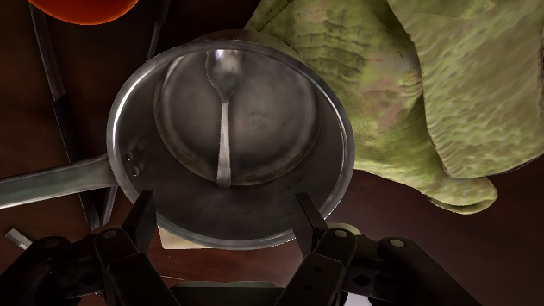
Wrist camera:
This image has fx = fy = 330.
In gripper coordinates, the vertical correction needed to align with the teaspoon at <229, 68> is 0.061 metres up.
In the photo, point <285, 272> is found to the right of the gripper.
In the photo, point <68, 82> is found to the left of the gripper.
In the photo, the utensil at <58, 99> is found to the left of the gripper.
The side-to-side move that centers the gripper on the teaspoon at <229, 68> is 0.004 metres to the right.
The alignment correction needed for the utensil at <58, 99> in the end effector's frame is 0.132 metres to the left and 0.036 metres up.
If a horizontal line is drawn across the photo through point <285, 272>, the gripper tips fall above it.
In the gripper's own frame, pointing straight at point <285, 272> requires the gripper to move down.
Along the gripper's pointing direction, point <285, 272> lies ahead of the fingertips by 0.160 metres.
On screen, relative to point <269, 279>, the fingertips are higher.
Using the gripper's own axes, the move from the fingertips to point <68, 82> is 0.128 metres to the left, 0.048 metres up and 0.121 metres forward.
